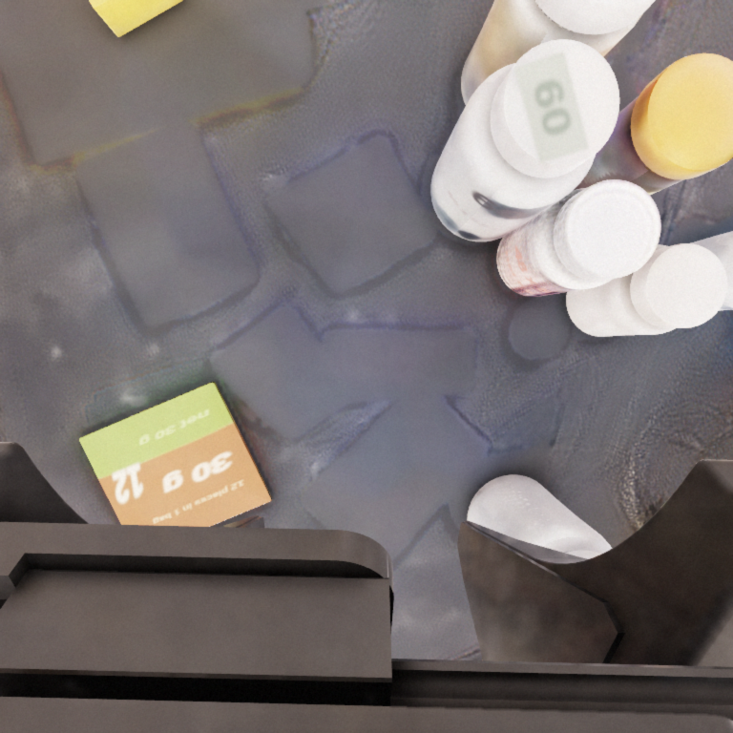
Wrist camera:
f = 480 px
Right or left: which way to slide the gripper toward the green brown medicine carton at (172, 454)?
Easy: left.
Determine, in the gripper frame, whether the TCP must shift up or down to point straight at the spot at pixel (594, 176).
In gripper coordinates, the vertical direction toward the spot at pixel (594, 176) is up.
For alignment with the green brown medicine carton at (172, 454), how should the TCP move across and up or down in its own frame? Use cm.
Move the gripper 10.4 cm to the left and 4.5 cm down.
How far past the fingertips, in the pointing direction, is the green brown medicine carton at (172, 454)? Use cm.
Close to 8.6 cm.
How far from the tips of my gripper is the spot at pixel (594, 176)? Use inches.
About 7.4 in.
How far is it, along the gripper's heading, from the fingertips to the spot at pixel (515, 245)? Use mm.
117 mm more.
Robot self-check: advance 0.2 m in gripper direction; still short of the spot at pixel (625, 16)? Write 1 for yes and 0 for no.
0
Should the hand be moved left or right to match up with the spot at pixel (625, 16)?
Right.
